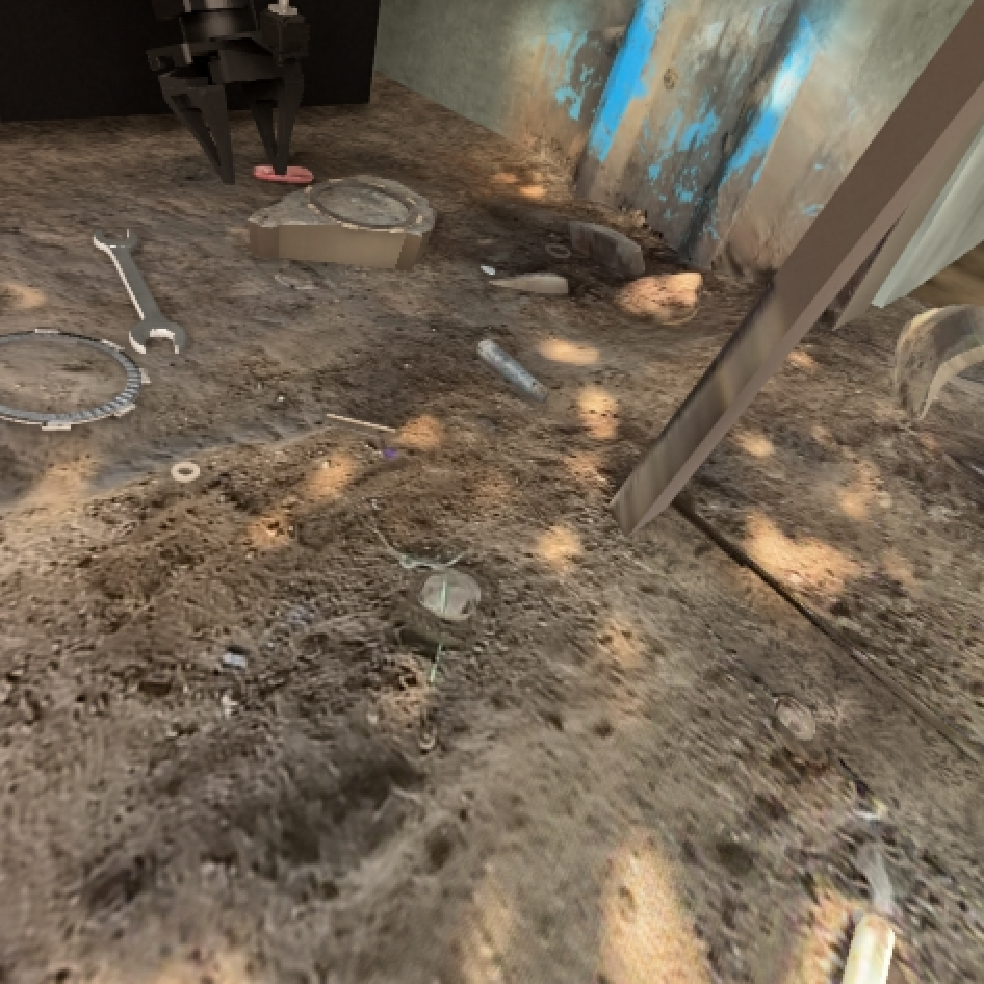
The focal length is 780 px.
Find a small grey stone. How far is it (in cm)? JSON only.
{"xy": [450, 593], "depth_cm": 48.0}
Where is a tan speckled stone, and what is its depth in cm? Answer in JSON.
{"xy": [683, 302], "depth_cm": 89.6}
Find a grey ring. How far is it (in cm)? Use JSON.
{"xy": [115, 406], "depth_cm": 54.7}
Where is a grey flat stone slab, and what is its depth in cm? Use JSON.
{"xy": [404, 250], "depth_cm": 81.5}
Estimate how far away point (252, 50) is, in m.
0.605
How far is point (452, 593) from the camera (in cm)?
48.0
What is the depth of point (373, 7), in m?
1.027
